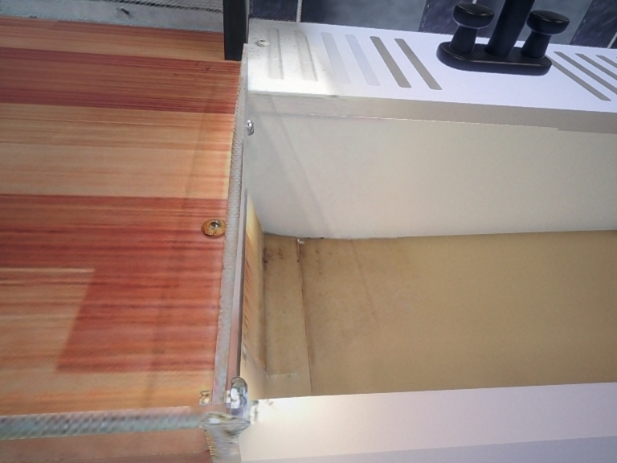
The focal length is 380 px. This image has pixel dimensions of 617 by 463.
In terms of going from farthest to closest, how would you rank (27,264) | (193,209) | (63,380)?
(193,209), (27,264), (63,380)

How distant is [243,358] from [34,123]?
0.405ft

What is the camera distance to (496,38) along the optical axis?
0.237 meters

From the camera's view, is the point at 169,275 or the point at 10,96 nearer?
the point at 169,275

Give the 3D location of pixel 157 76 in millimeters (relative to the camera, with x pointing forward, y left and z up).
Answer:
(189, 75, 76)

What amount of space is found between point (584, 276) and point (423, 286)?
11.0cm

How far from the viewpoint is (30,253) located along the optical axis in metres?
0.103

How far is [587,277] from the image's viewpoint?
9.93 inches

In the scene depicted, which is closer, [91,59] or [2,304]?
[2,304]

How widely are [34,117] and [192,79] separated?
71 millimetres

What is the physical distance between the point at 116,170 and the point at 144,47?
0.389ft

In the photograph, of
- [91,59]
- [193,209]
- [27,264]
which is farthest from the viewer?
[91,59]

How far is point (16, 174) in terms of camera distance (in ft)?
0.414

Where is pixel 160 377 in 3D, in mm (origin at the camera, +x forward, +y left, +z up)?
(83, 32, -32)

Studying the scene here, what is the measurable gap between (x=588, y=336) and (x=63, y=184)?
0.269 meters

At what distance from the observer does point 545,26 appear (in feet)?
0.755

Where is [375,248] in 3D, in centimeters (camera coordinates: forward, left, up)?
(26.3, -4.6, -1.2)

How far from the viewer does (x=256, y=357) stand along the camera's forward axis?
0.179 metres

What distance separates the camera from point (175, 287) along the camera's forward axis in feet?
0.329

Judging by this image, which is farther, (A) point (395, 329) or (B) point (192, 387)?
(A) point (395, 329)

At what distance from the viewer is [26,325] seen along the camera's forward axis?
0.290 ft

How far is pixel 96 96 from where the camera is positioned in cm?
16.9
